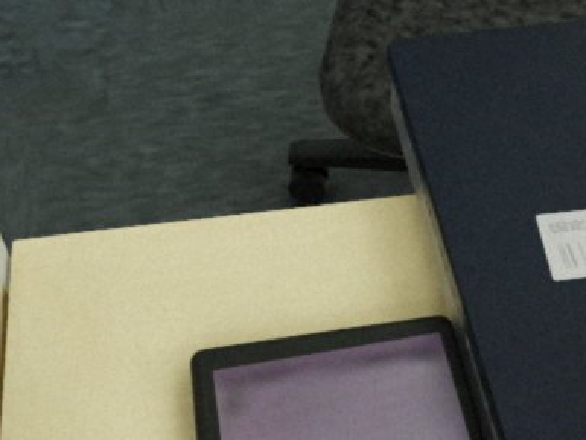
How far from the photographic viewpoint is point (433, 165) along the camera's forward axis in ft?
1.04

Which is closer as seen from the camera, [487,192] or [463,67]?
[487,192]

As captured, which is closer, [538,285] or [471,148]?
[538,285]

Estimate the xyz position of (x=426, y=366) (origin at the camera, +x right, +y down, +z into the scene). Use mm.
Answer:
(40, 44, 286)

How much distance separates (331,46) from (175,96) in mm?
642

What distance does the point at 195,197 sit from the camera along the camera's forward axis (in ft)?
4.23

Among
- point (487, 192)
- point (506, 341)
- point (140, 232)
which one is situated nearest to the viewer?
point (506, 341)

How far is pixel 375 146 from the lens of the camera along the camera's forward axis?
0.77 metres

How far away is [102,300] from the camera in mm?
315

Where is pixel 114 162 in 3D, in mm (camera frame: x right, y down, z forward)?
(-244, -80, 1329)

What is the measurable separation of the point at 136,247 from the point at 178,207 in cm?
95.5

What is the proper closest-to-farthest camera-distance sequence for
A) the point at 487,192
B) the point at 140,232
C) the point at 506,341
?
the point at 506,341 < the point at 487,192 < the point at 140,232

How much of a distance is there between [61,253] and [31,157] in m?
1.05

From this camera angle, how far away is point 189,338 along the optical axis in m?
0.31

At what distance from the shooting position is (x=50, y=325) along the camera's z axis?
0.31 meters

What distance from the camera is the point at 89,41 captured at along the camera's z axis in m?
1.48

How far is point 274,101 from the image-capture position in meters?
1.40

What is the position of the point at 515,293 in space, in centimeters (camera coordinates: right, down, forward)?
(6.7, 2.2, 28.4)

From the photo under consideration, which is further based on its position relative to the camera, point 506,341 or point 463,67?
point 463,67

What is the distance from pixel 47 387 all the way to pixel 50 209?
101.5 cm

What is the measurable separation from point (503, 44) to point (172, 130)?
3.427 feet

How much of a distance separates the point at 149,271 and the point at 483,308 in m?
0.11

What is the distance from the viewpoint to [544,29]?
0.36 metres
